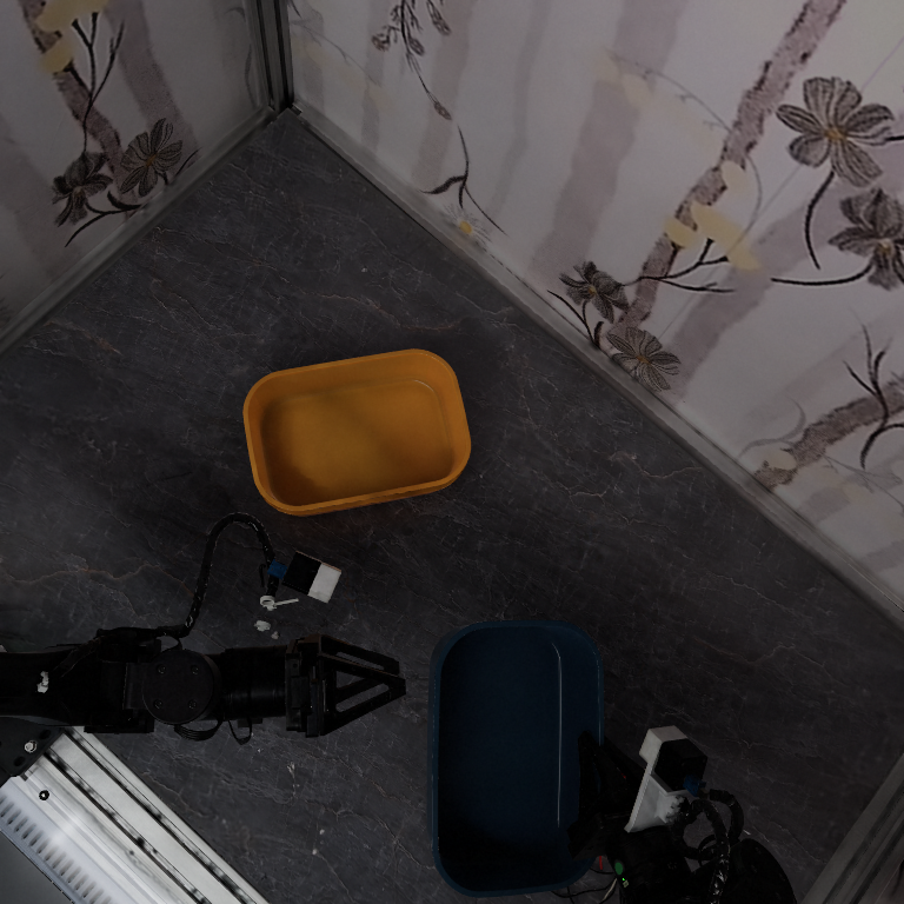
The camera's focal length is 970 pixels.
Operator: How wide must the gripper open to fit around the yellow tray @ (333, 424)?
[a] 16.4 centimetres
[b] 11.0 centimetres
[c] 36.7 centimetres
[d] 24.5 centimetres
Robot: [a] 16.4 centimetres
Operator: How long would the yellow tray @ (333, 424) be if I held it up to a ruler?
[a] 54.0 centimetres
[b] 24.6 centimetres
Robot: [b] 24.6 centimetres
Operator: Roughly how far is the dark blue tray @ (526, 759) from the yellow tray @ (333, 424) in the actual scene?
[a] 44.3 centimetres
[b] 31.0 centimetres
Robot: [a] 44.3 centimetres
